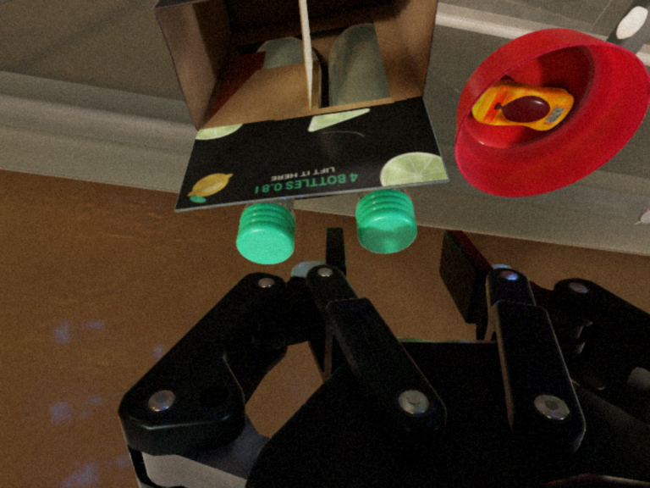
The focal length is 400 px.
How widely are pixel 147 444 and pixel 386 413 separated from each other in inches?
1.77

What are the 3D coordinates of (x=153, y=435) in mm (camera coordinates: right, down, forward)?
(-32, 35, 73)

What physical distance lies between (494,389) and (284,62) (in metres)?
0.215

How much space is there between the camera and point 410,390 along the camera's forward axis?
7.4 centimetres

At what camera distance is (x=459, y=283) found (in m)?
0.147

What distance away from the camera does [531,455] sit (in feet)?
0.228

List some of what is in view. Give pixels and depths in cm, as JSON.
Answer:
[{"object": "yellow-orange toy", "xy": [515, 101], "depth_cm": 28.1}, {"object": "white seed", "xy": [640, 17], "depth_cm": 25.3}]

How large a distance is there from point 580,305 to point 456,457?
0.227 ft

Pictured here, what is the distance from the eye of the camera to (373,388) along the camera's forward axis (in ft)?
0.249

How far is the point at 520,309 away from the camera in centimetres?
9.9

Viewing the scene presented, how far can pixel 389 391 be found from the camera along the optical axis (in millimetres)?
74

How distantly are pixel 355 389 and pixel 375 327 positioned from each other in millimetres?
15

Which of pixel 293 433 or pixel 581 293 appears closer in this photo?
pixel 293 433

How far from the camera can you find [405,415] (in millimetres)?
69

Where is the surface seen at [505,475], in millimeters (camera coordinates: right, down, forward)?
(30, 39, 66)

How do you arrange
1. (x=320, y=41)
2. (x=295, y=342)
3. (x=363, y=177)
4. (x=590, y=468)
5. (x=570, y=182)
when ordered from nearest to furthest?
(x=590, y=468), (x=295, y=342), (x=363, y=177), (x=320, y=41), (x=570, y=182)

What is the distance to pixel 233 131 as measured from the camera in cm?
18.8

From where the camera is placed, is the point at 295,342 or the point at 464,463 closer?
the point at 464,463
